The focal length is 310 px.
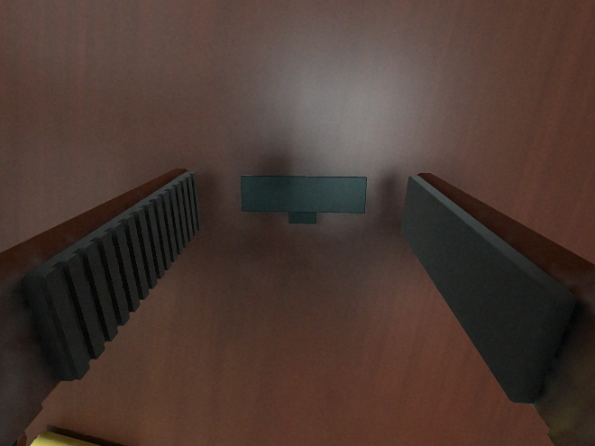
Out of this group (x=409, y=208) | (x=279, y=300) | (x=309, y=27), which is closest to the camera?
(x=409, y=208)

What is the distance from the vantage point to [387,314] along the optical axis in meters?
0.144

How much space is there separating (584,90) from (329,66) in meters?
0.100

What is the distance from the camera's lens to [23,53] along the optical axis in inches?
4.84

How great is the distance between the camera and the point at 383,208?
0.133m

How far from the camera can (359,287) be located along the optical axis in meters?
0.142

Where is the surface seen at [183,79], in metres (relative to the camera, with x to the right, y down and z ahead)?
(-0.047, -0.059, 0.123)

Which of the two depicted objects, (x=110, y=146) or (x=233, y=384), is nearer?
(x=110, y=146)

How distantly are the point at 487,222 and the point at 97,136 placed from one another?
0.482ft

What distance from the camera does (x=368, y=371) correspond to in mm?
152

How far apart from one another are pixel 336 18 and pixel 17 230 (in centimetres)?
17.0

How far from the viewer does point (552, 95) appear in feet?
0.394

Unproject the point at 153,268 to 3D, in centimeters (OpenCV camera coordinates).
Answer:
(-3.5, 1.1, 7.4)

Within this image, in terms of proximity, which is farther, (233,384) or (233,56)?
(233,384)

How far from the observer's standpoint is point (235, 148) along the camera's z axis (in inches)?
5.08

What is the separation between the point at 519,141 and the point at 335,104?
0.076m

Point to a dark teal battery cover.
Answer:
(269, 195)

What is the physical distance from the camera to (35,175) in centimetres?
13.5
